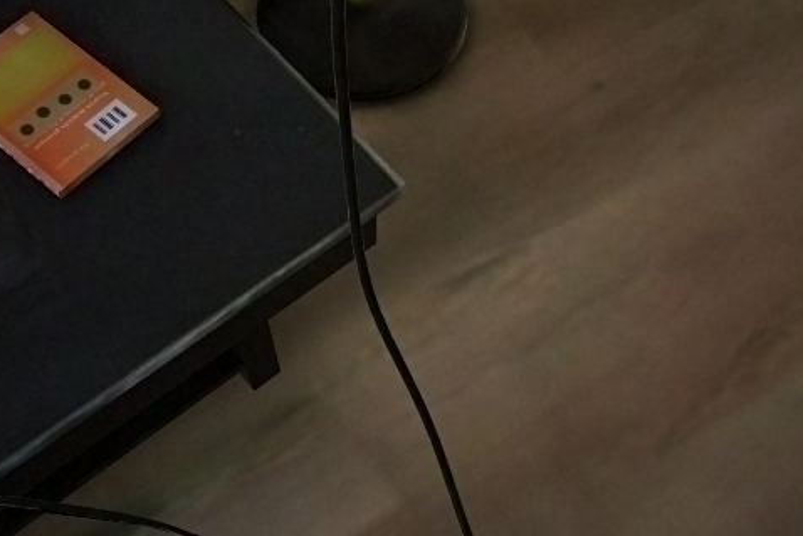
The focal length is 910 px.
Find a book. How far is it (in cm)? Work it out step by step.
Position in the image: (29, 78)
Endpoints: (3, 150), (86, 52)
Size in pixels = sqrt((86 - 3)^2 + (150 - 52)^2) = 128 px
True size ≈ 13.6 cm
Depth = focal length * true size / size in pixels = 910 * 13.6 / 128 = 96.7 cm
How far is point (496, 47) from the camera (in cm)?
147.9
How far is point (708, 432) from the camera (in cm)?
121.1
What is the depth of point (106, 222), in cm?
86.4
